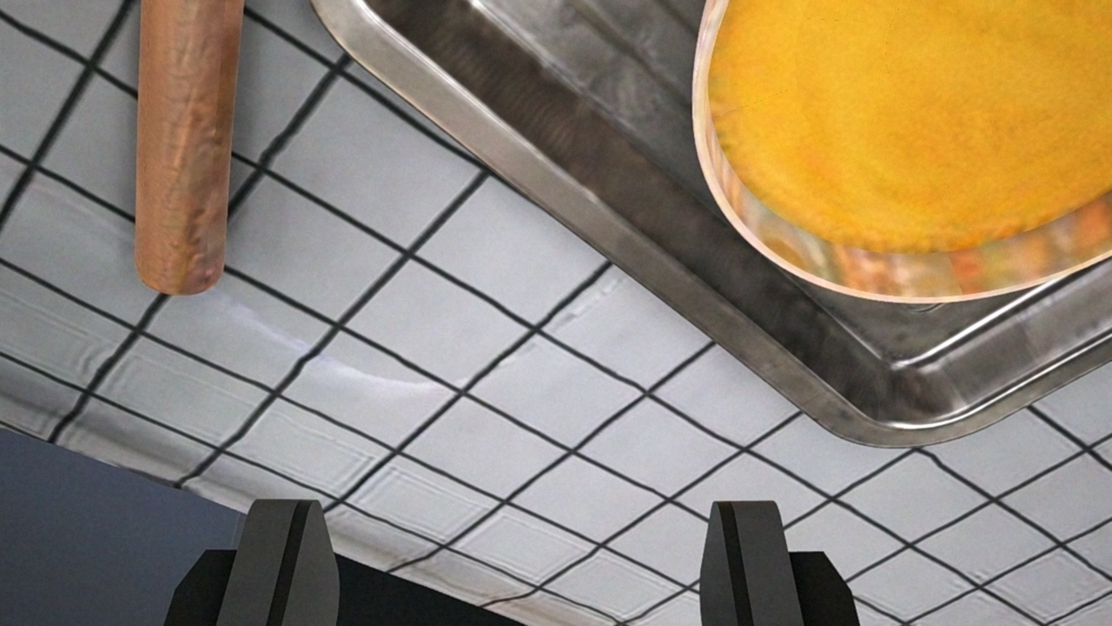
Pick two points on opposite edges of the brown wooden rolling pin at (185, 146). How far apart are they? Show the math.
True size ≈ 2.2 cm
Edges: (137, 145), (230, 148)
Size in the image = √((230 − 137)² + (148 − 145)²) = 93 px
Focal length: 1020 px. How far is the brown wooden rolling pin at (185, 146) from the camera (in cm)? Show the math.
Depth = focal length × true size ÷ size in the image = 1020 × 2.2 ÷ 93 = 24.1 cm
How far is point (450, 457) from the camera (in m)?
0.359
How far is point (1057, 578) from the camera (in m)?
0.421
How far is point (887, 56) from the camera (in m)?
0.208
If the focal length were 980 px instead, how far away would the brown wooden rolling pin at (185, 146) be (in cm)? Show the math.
Depth = focal length × true size ÷ size in the image = 980 × 2.2 ÷ 93 = 23.2 cm
